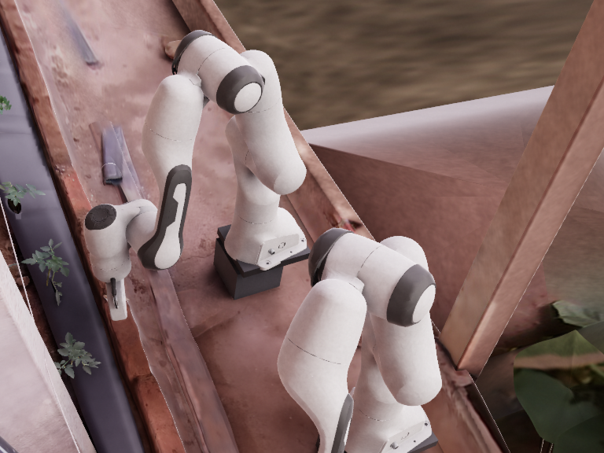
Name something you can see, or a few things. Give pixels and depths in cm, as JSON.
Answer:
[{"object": "green seedling", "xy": [79, 351], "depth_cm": 178.9}, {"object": "brown post", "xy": [571, 138], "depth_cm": 149.1}]

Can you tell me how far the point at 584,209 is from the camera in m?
2.717

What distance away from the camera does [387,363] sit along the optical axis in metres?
1.546

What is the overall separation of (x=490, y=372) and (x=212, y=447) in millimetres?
850

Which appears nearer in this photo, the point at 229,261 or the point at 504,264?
the point at 504,264

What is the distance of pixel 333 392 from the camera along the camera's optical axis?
1.259m

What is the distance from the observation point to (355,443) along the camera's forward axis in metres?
1.798

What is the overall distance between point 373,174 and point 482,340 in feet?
2.928

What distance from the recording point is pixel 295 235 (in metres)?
2.187

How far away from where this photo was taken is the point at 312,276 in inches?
52.45

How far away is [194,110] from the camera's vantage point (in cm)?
164.4

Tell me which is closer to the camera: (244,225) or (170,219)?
(170,219)

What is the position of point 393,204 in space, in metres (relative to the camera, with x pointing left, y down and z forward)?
(-0.288, -0.071, 2.601)

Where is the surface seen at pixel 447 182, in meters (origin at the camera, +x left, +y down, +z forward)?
(-0.475, -0.143, 2.710)

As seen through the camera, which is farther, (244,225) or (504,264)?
(244,225)

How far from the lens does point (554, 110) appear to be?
152.7cm

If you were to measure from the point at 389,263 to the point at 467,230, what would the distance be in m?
1.322

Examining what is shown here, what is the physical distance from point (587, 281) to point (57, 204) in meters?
1.560
